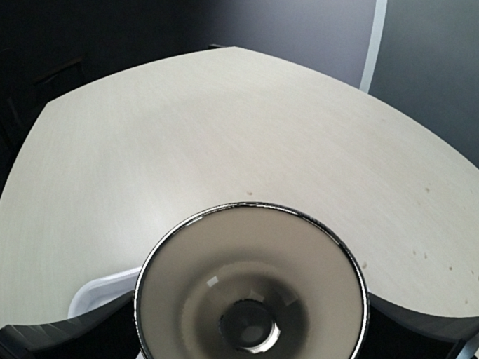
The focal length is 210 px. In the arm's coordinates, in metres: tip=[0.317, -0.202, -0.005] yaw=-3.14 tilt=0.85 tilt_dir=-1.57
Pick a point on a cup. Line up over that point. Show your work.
Cup: pixel (214, 287)
Where the gripper would land: (244, 321)
Gap right in the picture ~ -0.017 m
Gap up in the picture ~ 0.018 m
Picture right, in the arm's axes = (cos(yaw), sin(yaw)) = (cos(-3.14), sin(-3.14)) = (-1.000, -0.002)
Picture up, in the arm's axes = (-sin(yaw), cos(yaw)) = (0.002, -1.000)
Move = gap right * picture right + gap up * picture up = -0.017 * (-1.000, -0.002) + 0.018 * (0.002, -1.000) = (0.017, -0.018) m
New position = tip + move = (0.317, -0.202) + (0.017, -0.018) = (0.334, -0.220) m
Length of the move = sqrt(0.017**2 + (-0.018)**2) = 0.025 m
Already lined up (within 0.02 m)? 0.025 >= 0.02, so no
